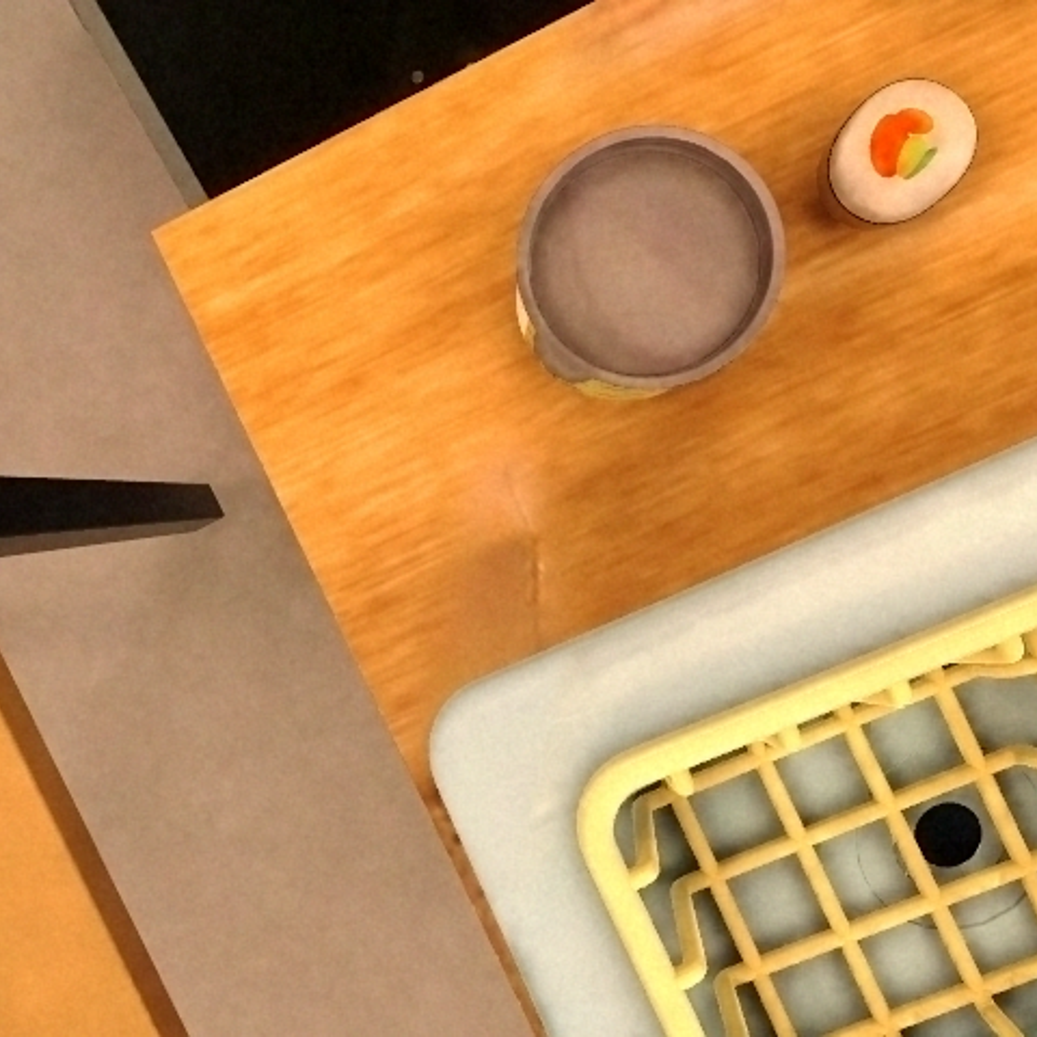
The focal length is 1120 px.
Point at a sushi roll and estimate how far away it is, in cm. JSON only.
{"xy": [871, 171], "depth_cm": 29.8}
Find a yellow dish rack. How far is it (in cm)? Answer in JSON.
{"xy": [876, 677], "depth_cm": 24.3}
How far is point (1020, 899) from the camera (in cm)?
30.0
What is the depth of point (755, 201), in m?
0.281
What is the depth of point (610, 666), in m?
0.258
